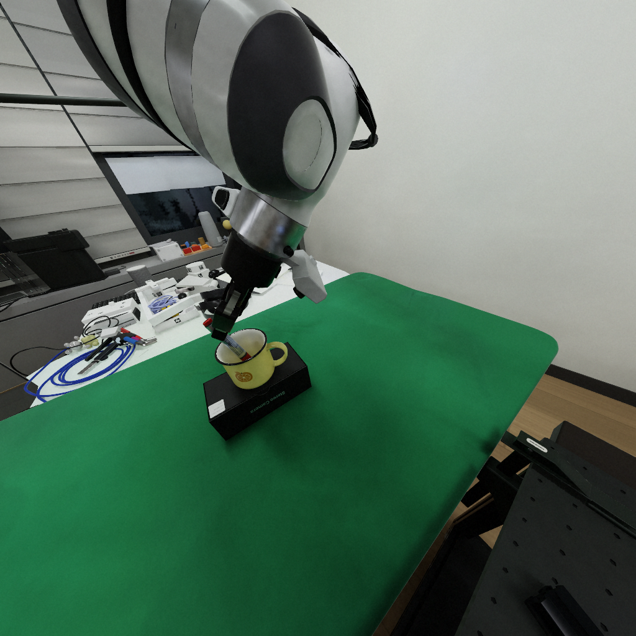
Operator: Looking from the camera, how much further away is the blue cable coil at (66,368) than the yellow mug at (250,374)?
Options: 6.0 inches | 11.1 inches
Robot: 11.1 inches
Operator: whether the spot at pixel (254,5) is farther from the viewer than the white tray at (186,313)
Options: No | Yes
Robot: No
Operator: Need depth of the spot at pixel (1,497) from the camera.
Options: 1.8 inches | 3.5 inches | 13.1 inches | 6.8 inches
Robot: 13.1 inches
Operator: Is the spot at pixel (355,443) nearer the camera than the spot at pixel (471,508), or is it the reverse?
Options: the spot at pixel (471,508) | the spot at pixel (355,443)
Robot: the spot at pixel (355,443)
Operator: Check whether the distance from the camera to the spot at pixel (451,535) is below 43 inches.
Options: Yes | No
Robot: Yes
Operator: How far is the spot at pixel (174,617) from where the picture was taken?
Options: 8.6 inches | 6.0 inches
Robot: 8.6 inches
